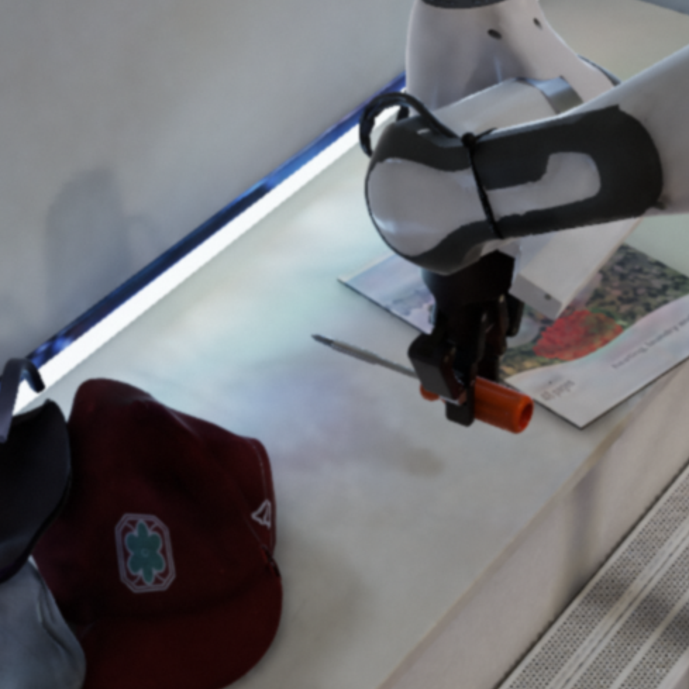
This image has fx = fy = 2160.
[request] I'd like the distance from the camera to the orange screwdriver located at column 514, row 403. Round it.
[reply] The orange screwdriver located at column 514, row 403 sits about 159 centimeters away.
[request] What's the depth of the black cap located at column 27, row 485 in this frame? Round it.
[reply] Roughly 155 centimeters from the viewpoint.
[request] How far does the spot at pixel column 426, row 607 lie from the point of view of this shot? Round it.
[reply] I'd estimate 156 centimeters.
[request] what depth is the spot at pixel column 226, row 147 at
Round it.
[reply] I'd estimate 185 centimeters.
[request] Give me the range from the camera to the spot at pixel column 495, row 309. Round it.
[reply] I'd estimate 156 centimeters.
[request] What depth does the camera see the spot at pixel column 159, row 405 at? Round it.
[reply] Its depth is about 156 centimeters.
